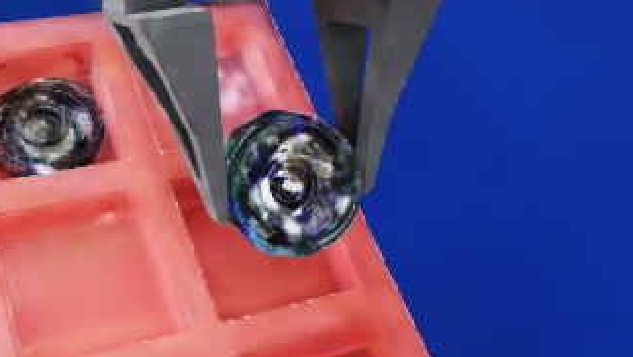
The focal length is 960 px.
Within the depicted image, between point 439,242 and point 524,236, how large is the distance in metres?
0.129

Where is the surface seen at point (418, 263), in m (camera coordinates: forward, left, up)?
(1.318, -0.141, -0.118)

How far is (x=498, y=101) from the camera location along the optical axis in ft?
5.023

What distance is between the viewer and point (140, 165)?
388 millimetres

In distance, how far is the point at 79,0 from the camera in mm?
1515

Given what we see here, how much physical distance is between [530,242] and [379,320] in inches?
41.20

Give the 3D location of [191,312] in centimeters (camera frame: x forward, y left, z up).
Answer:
(35.1, 4.6, -4.9)

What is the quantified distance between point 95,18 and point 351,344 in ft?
0.614

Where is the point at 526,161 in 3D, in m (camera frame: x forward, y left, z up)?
(1.463, -0.320, 0.025)

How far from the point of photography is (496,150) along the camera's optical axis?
57.78 inches

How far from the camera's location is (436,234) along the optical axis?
1353 mm

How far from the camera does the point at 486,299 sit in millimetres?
1301

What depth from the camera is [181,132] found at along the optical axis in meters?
0.326

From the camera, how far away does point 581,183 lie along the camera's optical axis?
4.772 feet

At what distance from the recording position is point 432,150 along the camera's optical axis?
4.746 ft
